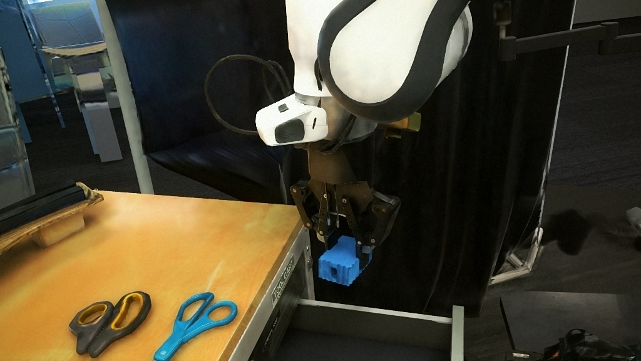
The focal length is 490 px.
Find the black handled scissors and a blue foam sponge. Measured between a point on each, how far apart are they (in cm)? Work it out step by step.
Black handled scissors: at (109, 333), depth ≈ 53.6 cm
Blue foam sponge: at (343, 267), depth ≈ 57.7 cm
Gap across the image ≈ 26.6 cm
Depth gap = 57.7 - 53.6 = 4.1 cm
Total distance = √(gap across the image² + depth gap²) = √(26.6² + 4.1²) = 26.9 cm
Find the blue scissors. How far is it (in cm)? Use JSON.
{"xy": [188, 332], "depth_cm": 53.3}
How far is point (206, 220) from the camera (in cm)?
76.1
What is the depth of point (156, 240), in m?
0.72
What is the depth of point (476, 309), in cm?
177.4
